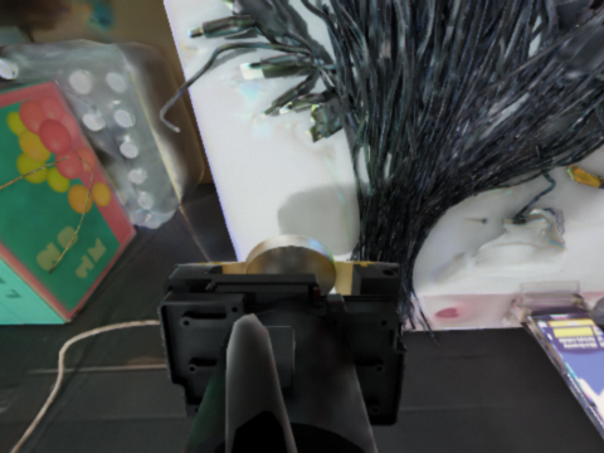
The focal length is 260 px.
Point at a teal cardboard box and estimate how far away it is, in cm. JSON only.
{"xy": [37, 219], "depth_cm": 39.9}
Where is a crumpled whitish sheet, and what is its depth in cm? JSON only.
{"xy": [525, 251], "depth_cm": 25.1}
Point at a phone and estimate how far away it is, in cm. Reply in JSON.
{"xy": [603, 379], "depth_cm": 27.3}
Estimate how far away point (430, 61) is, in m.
0.17
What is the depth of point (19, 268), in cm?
37.3
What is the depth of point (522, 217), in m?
0.25
